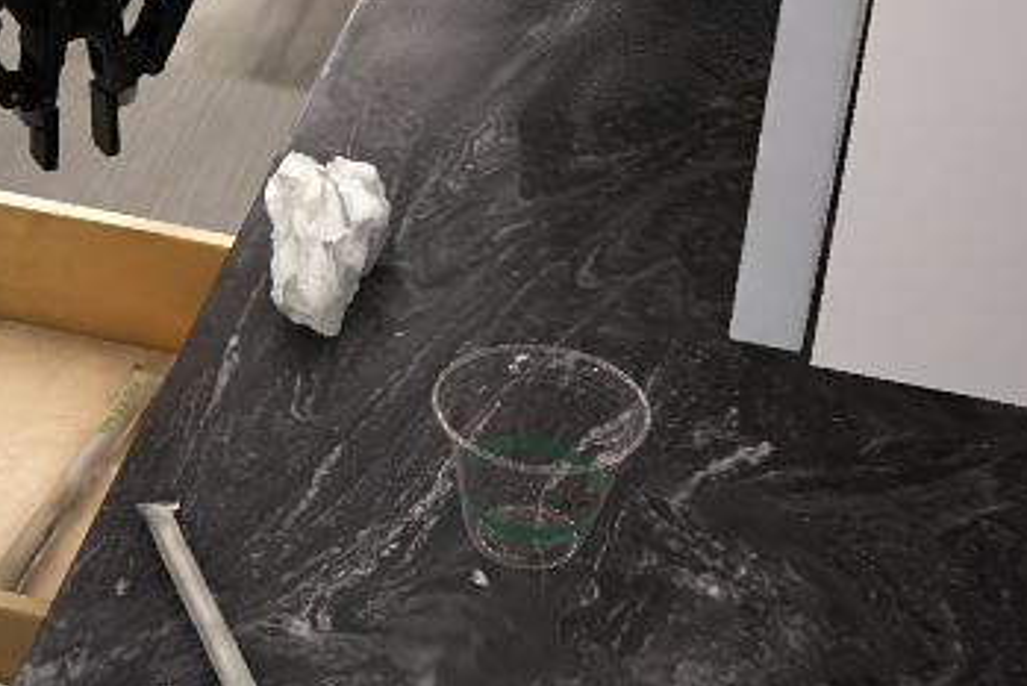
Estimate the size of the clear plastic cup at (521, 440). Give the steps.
True size ≈ 9.7 cm
Edge pixels: (469, 532), (574, 350)
Size in the image = √((574 - 469)² + (532 - 350)²) = 210 px
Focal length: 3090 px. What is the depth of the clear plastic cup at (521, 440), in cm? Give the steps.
Depth = focal length × true size / size in the image = 3090 × 9.7 / 210 = 142.7 cm
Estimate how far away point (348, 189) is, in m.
1.59
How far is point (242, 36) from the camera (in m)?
3.59
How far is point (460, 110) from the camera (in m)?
1.77
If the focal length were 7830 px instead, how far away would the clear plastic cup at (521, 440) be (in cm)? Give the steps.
Depth = focal length × true size / size in the image = 7830 × 9.7 / 210 = 361.7 cm
